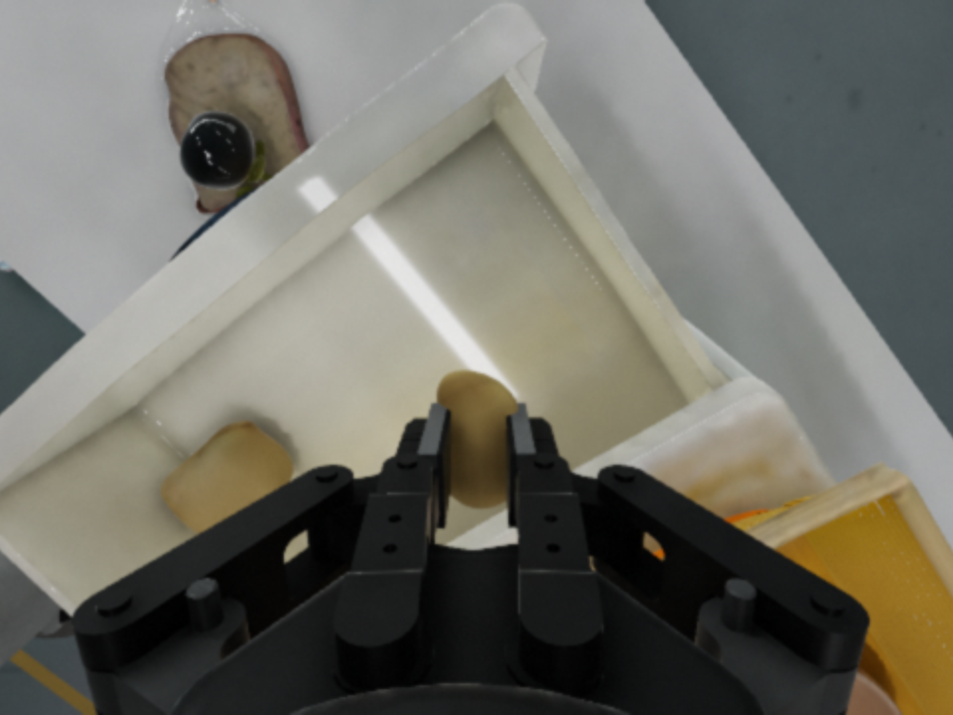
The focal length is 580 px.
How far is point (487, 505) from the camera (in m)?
0.17
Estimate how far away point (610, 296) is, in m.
0.40
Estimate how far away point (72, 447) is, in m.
0.38
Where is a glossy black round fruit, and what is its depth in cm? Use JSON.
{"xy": [225, 157], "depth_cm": 46.8}
